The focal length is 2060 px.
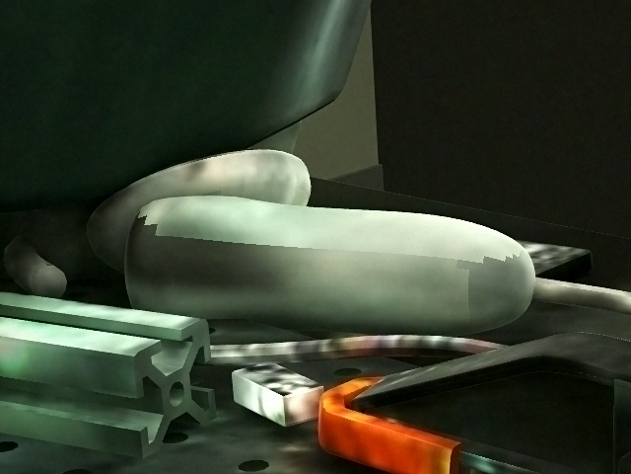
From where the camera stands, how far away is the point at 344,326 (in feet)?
1.638

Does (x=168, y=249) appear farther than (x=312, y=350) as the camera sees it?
Yes

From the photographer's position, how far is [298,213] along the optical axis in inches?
19.83

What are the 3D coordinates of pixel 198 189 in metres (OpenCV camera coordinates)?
(-0.029, -0.012, 0.511)

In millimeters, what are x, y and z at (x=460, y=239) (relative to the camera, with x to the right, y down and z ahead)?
(34, 1, 488)

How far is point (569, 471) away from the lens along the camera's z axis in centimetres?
37.0

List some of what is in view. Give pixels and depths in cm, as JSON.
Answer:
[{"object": "white rounded cylinder", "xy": [282, 256], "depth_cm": 49.6}]

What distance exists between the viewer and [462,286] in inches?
19.05

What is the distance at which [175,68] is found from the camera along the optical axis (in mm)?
502

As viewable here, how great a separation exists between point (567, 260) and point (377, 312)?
8.8cm

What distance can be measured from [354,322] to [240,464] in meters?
0.092

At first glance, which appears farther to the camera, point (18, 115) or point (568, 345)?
point (18, 115)

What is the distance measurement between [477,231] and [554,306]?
0.059 metres

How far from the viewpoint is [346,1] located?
1.853ft

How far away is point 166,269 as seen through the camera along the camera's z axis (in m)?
0.501

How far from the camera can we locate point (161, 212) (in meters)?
0.507

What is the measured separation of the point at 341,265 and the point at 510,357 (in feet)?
0.386

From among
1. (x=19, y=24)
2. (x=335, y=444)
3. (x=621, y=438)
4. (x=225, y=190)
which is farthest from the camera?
(x=225, y=190)
